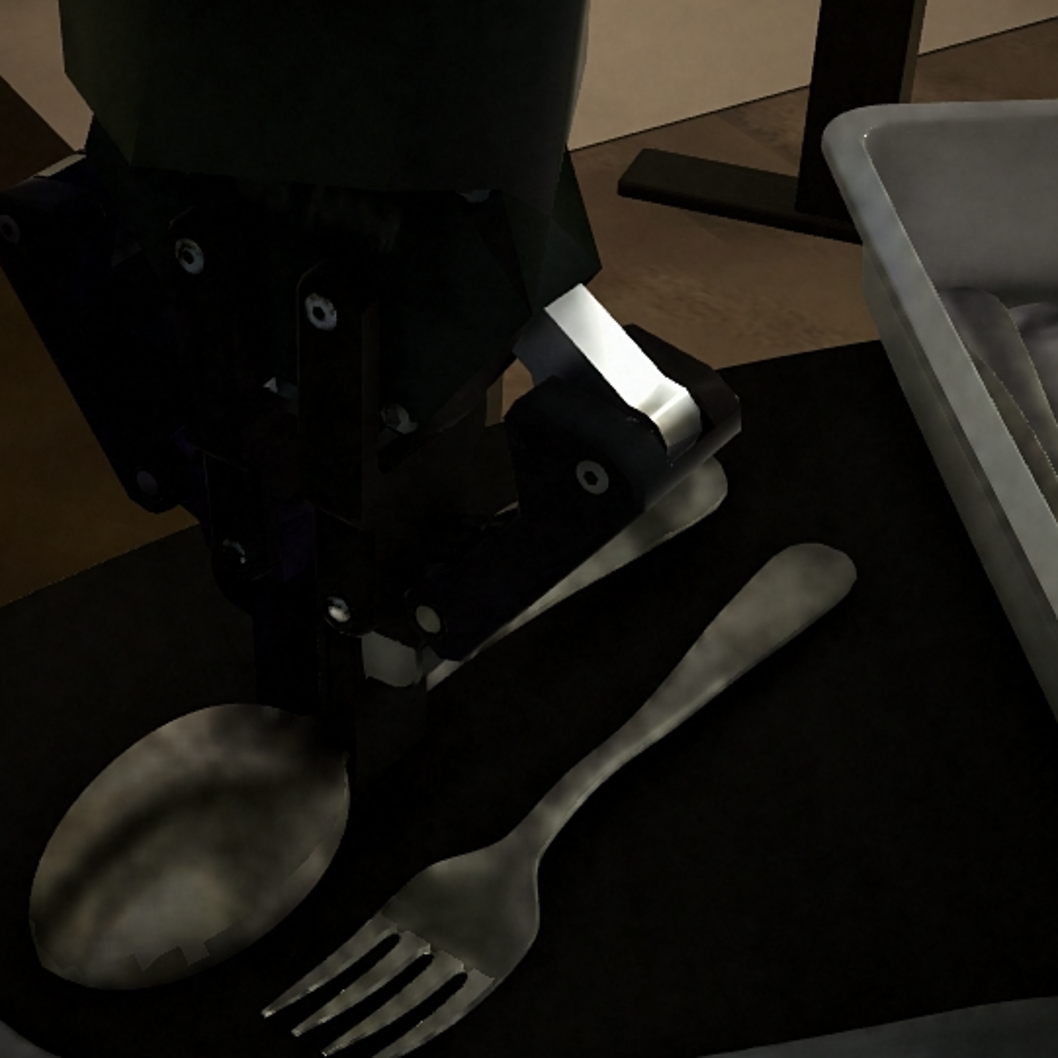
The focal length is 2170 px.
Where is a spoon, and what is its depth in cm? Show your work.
Location: (257, 804)
Edge pixels: (39, 959), (336, 737)
Size in the image = √((336 − 39)² + (959 − 737)²) = 371 px
Actual size ≈ 6.2 cm
Depth = focal length × actual size ÷ size in the image = 2170 × 6.2 ÷ 371 = 36.3 cm
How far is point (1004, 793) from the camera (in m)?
0.381
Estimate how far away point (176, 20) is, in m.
0.268
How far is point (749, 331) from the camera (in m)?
1.870
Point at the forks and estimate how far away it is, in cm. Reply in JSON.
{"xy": [501, 908], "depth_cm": 35.6}
